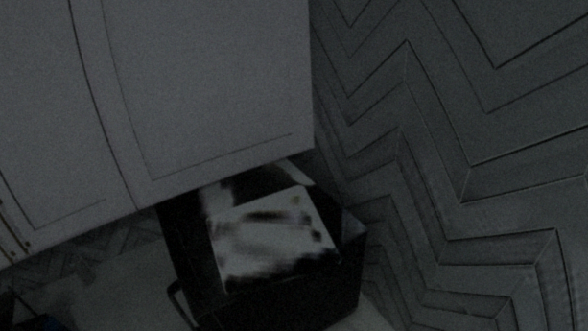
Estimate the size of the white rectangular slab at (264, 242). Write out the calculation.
Actual span ≈ 21.4 cm
Edges: (216, 259), (323, 223)
Span in the image = √((323 - 216)² + (259 - 223)²) = 113 px
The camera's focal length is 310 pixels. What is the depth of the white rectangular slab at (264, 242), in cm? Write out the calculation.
Depth = focal length · actual span / span in the image = 310 · 21.4 / 113 = 58.7 cm
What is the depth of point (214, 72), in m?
0.569
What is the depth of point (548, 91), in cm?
25.3
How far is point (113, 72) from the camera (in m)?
0.447
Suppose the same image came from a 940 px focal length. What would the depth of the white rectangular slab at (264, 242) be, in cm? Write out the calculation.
Depth = focal length · actual span / span in the image = 940 · 21.4 / 113 = 178.0 cm
